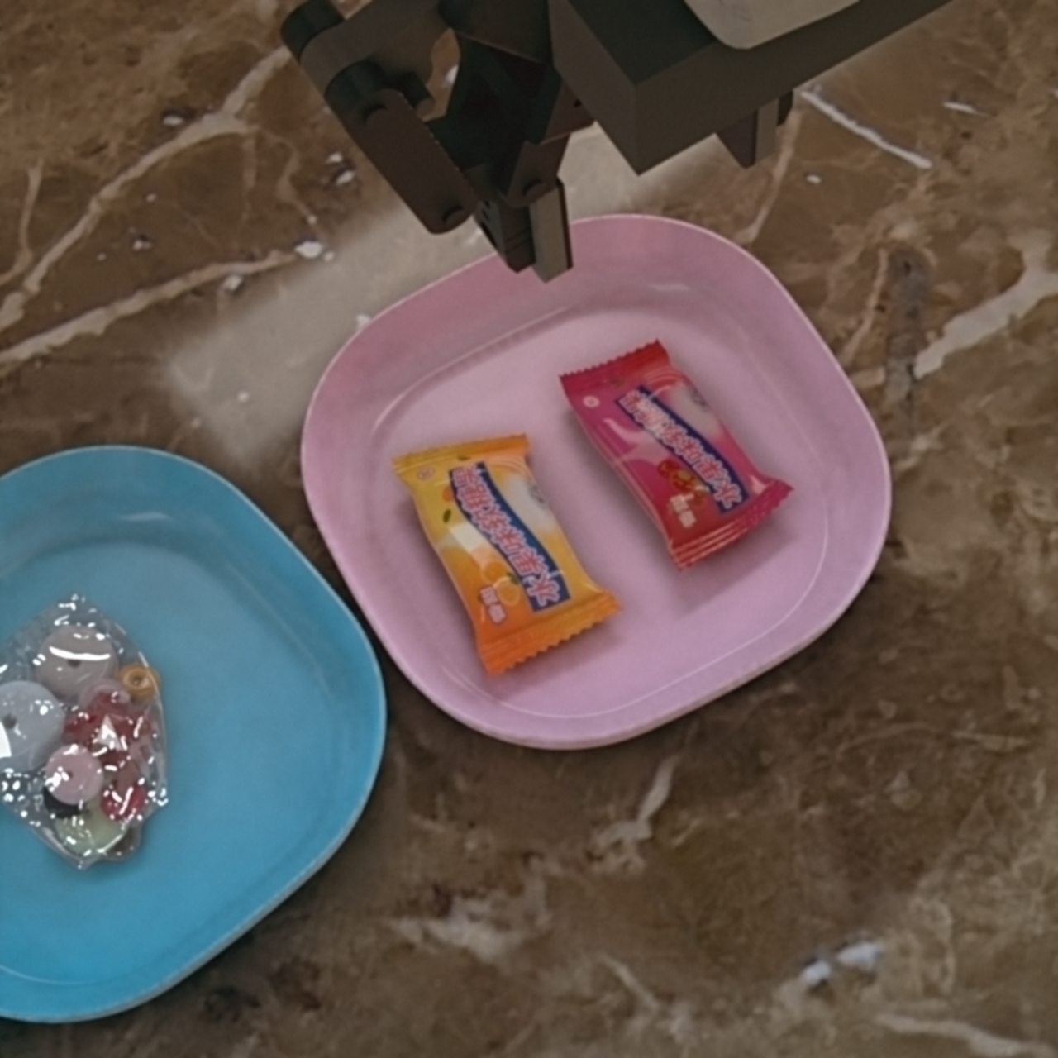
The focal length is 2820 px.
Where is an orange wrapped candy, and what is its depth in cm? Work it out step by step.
Location: (528, 566)
Opposite edges: (444, 566), (551, 511)
Span in the image = √((551 - 444)² + (566 - 511)²) = 120 px
Actual span ≈ 3.0 cm
Distance from the camera = focal length × actual span / span in the image = 2820 × 3.0 / 120 = 70.5 cm
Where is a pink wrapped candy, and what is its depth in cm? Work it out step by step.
Location: (651, 444)
Opposite edges: (619, 476), (715, 411)
Span in the image = √((715 - 619)² + (476 - 411)²) = 116 px
Actual span ≈ 3.0 cm
Distance from the camera = focal length × actual span / span in the image = 2820 × 3.0 / 116 = 72.9 cm
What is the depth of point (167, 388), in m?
0.734
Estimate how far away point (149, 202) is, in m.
0.760
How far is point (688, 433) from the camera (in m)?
0.700
